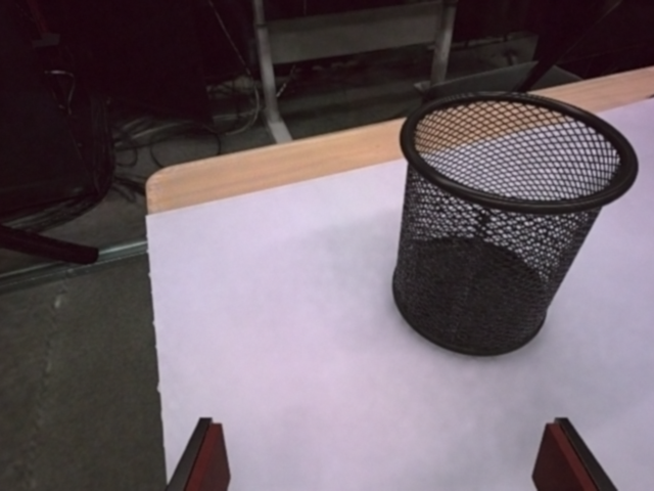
(1) Depth reading at the surface at (77, 478) (metres)?
Solution: approximately 0.770 m
(2) Which of the two, the black mesh cup at (462, 292) or the surface at (197, 345), is further from the camera?
Solution: the surface at (197, 345)
(3) Let me know the depth of the surface at (623, 248). Measure in metres.
Solution: approximately 0.253 m
(4) From the black mesh cup at (462, 292), how far is the surface at (317, 427) (metres)?
Solution: approximately 0.087 m
